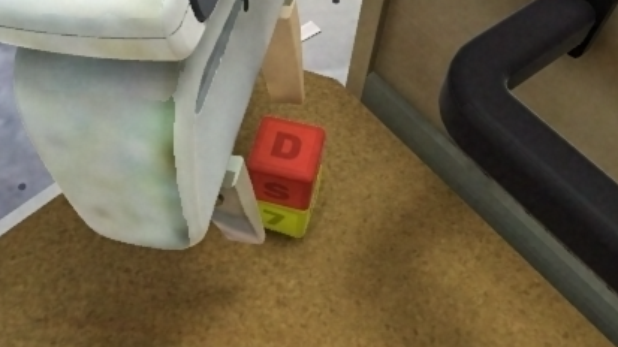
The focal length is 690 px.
Between the spot at 416,187 and the red block located at 280,141, which is further from where the shot was taken? the spot at 416,187
Quick one: depth of the spot at 537,316? ~384 mm
Give the depth of the spot at 398,335 relative to the camera. ~372 mm
Camera-to-spot at 549,168 range? ~245 mm
Depth estimate for the spot at 371,112, please. ~446 mm
Can you tell how far the spot at 225,307 is from the camera? ~373 mm
Find the real distance, not the image one, between the spot at 371,112 and the red block located at 280,141. ~115 mm
Depth of the spot at 566,27 from the viewer? ~282 mm
